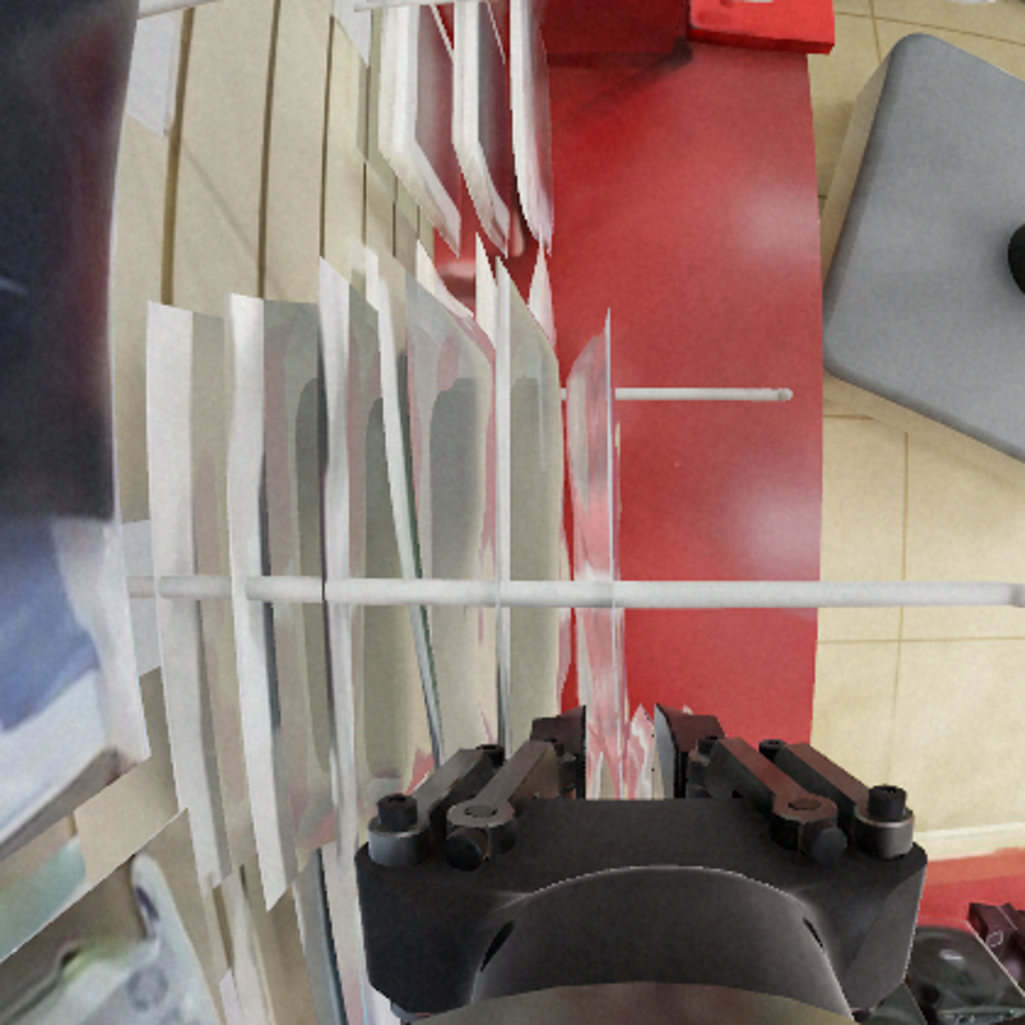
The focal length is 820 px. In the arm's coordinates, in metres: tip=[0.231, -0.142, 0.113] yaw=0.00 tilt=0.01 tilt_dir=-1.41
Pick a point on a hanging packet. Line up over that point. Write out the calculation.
Hanging packet: pixel (538, 506)
Going straight down, the gripper lands at: (618, 694)
Offset right in the picture: about -0.024 m
Offset up in the picture: about 0.059 m
Picture right, in the arm's axes = (cos(yaw), sin(yaw)) = (cos(0.00), sin(0.00)) = (1.000, 0.000)
Picture up, in the arm's axes = (-sin(yaw), cos(yaw)) = (0.000, 1.000)
Move = offset right * picture right + offset up * picture up = -0.024 * (1.000, 0.000) + 0.059 * (0.000, 1.000) = (-0.024, 0.059) m
New position = tip + move = (0.231, -0.142) + (-0.024, 0.059) = (0.207, -0.083) m
Distance to move = sqrt((-0.024)^2 + 0.059^2) = 0.064 m
Lined up to begin with (within 0.02 m)? 0.064 >= 0.02, so no
